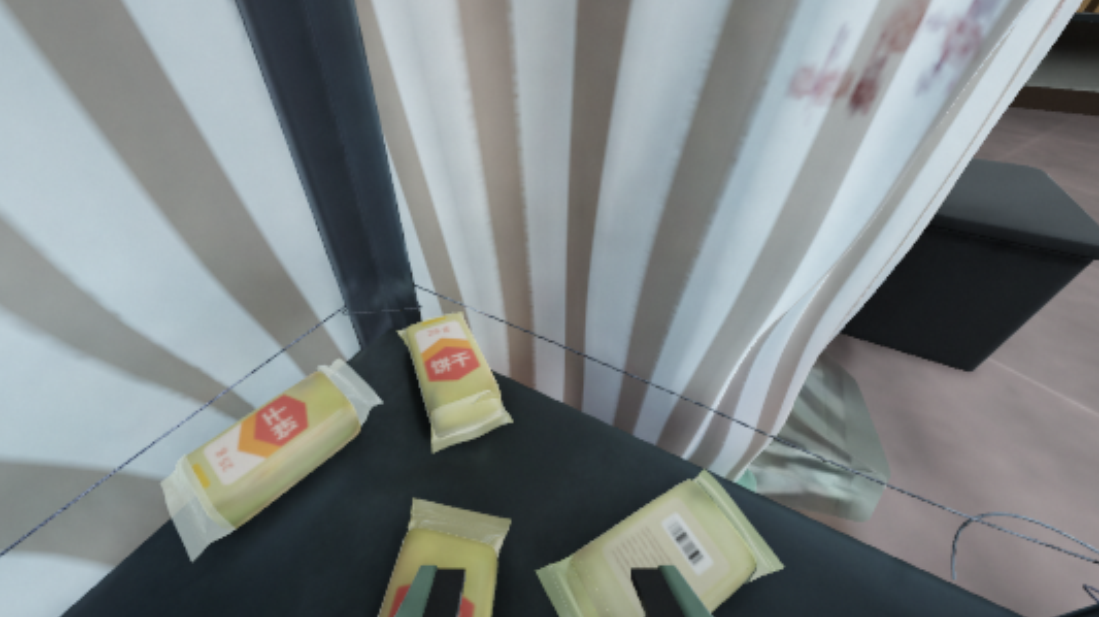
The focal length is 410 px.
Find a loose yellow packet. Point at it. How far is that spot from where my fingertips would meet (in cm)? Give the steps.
Where the fingertips would meet: pixel (547, 603), depth ≈ 10.9 cm
Loose yellow packet: pixel (446, 399), depth ≈ 20.2 cm
Forward = object depth - fingertip depth = 20.2 - 10.9 = 9.3 cm
Right of the fingertips ≈ -4.3 cm
Down from the fingertips ≈ -2.8 cm
Straight-line distance = √(forward² + right² + down²) = √(9.3² + (-4.3)² + (-2.8)²) = 10.6 cm
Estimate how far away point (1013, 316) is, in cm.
69.0
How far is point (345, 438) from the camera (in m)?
0.21
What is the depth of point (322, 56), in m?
0.17
